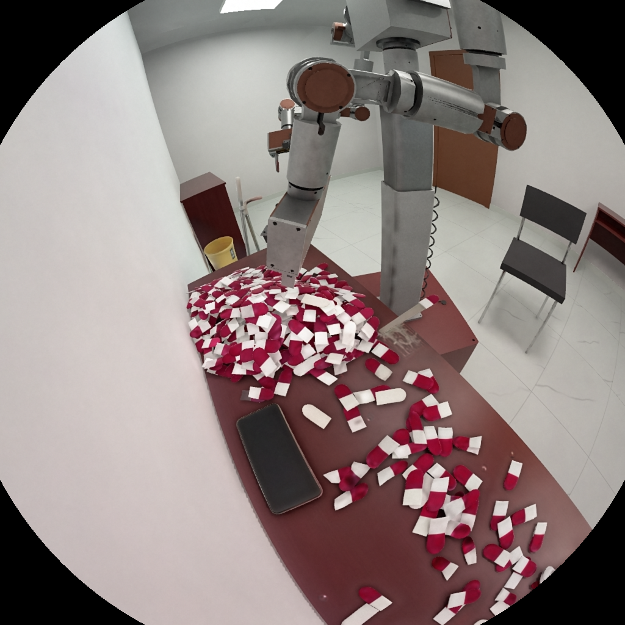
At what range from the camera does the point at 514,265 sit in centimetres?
93.4

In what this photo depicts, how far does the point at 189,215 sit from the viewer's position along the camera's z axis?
68.19 inches

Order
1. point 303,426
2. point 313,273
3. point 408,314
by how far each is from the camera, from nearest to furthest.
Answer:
point 303,426
point 408,314
point 313,273

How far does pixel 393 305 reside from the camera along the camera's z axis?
95.5cm

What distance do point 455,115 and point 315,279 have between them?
1.480 feet

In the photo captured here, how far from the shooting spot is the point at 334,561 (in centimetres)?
20.2

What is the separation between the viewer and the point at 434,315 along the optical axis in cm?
100.9

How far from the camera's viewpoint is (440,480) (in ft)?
0.82

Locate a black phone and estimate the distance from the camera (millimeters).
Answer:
[281, 448], 322 millimeters

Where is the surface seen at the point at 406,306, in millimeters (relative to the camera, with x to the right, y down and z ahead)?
(394, -24, 970)

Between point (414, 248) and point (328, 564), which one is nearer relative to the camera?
point (328, 564)

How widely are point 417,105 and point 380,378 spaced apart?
407 mm

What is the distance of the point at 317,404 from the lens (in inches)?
14.96

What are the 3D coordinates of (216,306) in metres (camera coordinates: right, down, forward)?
(-0.214, -0.014, 0.519)

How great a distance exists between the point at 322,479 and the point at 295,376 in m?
0.19

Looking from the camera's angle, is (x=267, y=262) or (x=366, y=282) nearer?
(x=267, y=262)

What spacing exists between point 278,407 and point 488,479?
355 millimetres

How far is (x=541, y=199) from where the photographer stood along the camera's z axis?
0.82 metres
